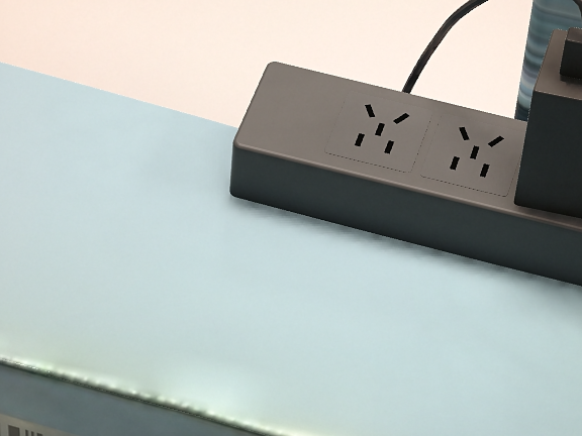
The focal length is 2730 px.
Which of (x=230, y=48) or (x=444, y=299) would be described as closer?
(x=444, y=299)

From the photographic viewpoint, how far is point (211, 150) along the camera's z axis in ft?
3.799

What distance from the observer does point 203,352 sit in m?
1.082

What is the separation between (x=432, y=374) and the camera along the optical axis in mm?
1081

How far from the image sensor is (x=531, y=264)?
1.119 meters

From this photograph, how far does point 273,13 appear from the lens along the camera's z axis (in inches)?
63.86

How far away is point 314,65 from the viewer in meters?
1.593

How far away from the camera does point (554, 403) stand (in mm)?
1075

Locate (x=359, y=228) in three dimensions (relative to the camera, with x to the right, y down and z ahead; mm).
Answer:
(28, 4, 1133)

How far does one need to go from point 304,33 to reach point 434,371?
1.831 feet

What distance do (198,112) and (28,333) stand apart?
0.490 metres

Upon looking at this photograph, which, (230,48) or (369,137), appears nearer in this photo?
(369,137)

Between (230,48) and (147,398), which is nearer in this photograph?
(147,398)

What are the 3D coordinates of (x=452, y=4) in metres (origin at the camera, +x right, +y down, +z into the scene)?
(0.097, -0.128, 1.636)

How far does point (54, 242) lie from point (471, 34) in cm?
55.4

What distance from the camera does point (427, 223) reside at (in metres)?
1.120

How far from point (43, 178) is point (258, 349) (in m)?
0.127
